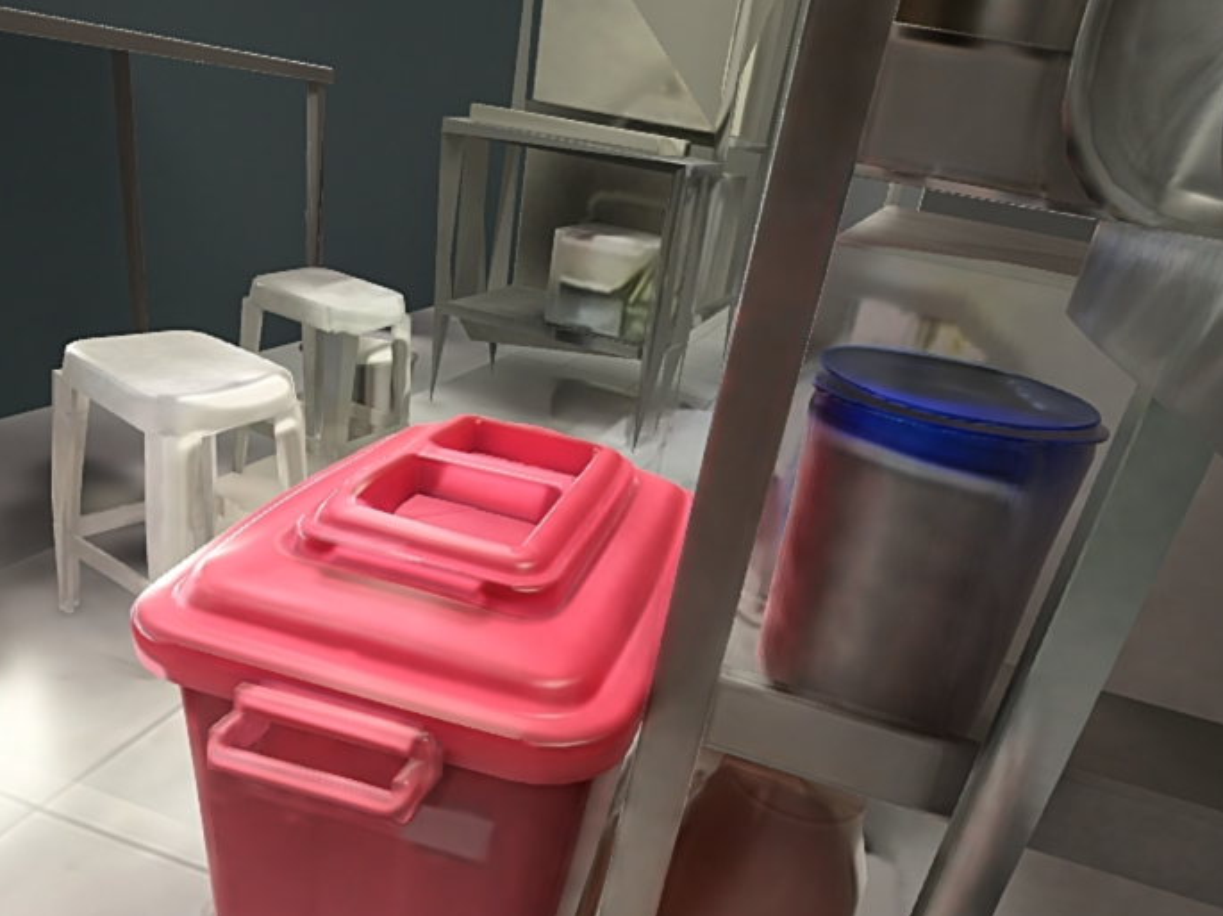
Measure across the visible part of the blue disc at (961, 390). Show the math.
Physical size ≈ 14.5 cm
Opposite edges: (819, 359), (1101, 421)
Size in the image = √((1101 - 819)² + (421 - 359)²) = 289 px
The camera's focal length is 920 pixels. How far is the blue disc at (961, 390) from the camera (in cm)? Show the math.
Depth = focal length × physical size / size in the image = 920 × 14.5 / 289 = 46.2 cm
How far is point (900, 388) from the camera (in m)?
0.48
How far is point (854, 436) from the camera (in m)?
0.47
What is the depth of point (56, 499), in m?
1.45
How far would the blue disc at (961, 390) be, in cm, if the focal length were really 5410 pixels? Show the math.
Depth = focal length × physical size / size in the image = 5410 × 14.5 / 289 = 271.4 cm
